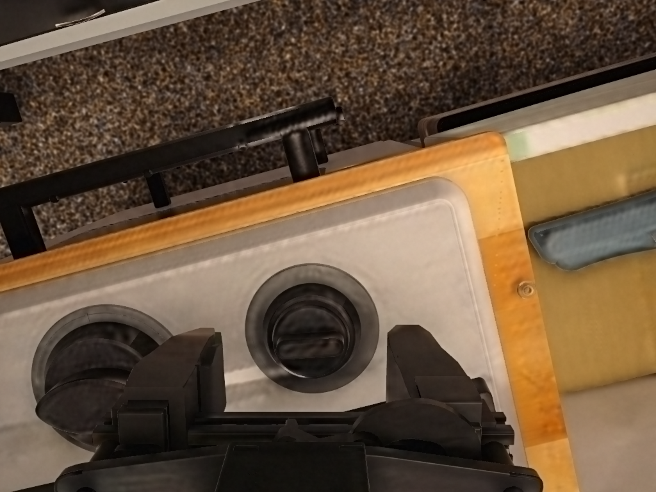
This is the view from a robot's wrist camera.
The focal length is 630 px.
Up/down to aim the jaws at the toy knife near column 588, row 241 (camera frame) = up
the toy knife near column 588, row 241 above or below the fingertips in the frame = above
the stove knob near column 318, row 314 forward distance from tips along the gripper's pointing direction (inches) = 0.9
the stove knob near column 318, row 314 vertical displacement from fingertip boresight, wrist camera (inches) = up: 0.4
